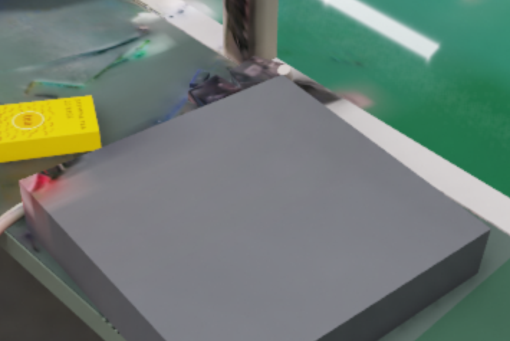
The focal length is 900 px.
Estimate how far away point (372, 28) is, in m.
1.018
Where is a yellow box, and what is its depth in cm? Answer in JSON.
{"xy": [36, 121], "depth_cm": 78.5}
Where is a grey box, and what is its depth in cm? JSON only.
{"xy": [300, 259], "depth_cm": 65.4}
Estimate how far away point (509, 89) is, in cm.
95.3
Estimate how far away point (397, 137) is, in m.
0.858
